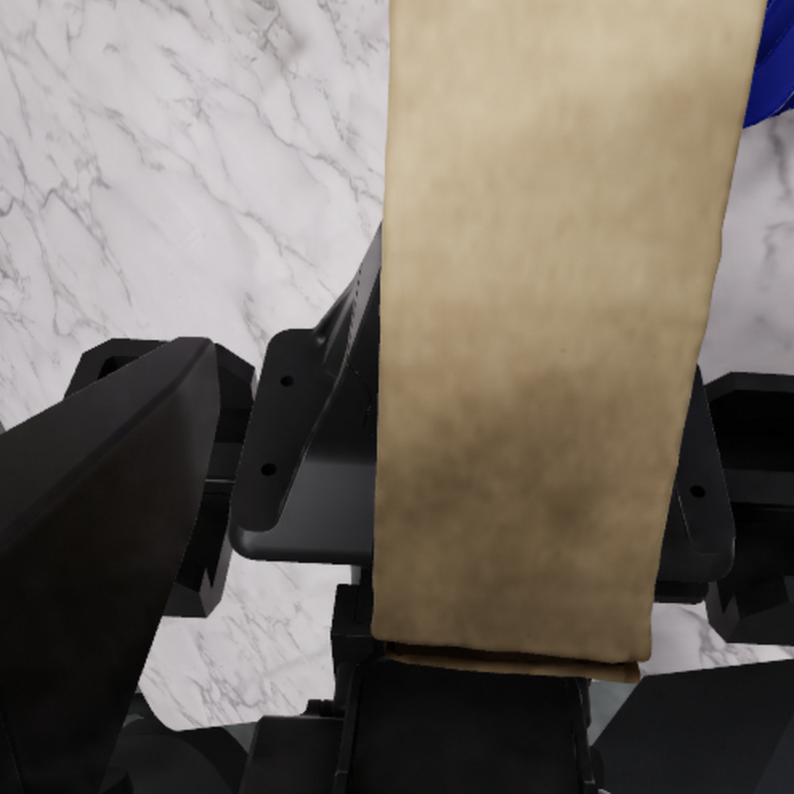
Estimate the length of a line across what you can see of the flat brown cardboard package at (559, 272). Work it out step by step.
True size ≈ 3.2 cm
Endpoints: (382, 267), (715, 277)
Size in the image = √((715 − 382)² + (277 − 267)²) = 333 px
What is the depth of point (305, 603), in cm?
67.0
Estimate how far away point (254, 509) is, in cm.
17.8
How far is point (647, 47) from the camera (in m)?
0.078
